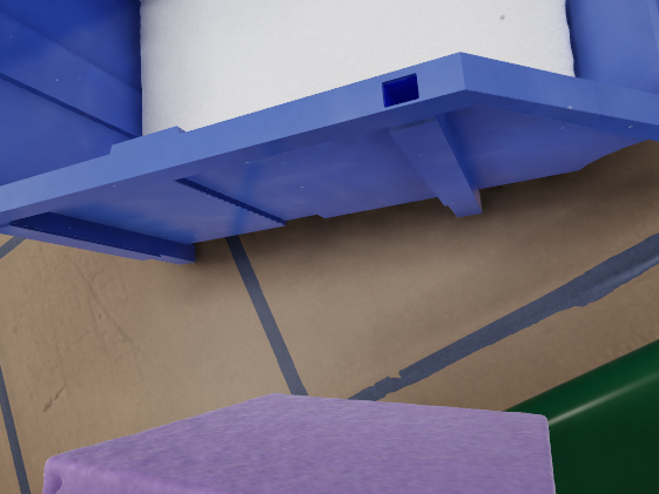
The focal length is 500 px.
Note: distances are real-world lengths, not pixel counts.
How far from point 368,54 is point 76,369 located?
0.985ft

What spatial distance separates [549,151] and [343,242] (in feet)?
0.41

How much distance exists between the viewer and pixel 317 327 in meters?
0.29

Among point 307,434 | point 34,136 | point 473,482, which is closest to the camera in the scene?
point 473,482

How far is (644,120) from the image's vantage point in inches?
6.54

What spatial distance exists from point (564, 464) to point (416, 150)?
122mm

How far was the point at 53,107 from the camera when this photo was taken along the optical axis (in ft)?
0.92

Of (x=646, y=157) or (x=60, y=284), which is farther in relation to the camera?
(x=60, y=284)

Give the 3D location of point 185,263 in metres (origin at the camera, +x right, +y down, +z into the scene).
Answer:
(-0.099, 0.011, 0.339)

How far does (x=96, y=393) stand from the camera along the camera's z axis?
1.163 feet

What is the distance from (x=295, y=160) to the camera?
0.20 m

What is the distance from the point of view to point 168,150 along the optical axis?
0.573ft

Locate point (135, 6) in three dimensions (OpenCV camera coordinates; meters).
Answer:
(-0.137, -0.169, 0.355)

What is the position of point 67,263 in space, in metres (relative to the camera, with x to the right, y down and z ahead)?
(-0.204, 0.013, 0.388)

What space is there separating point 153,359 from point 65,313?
0.310 feet

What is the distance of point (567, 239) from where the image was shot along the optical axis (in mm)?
249

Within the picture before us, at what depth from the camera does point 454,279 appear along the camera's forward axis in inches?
10.56

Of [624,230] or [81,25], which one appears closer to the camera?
[624,230]

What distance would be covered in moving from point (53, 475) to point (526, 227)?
24.3 centimetres

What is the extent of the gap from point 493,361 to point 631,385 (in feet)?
0.28

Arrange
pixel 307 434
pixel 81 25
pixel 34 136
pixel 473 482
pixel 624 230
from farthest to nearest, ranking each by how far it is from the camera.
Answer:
pixel 81 25, pixel 34 136, pixel 624 230, pixel 307 434, pixel 473 482

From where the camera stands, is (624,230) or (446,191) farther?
(624,230)

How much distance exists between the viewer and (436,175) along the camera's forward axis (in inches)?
7.78
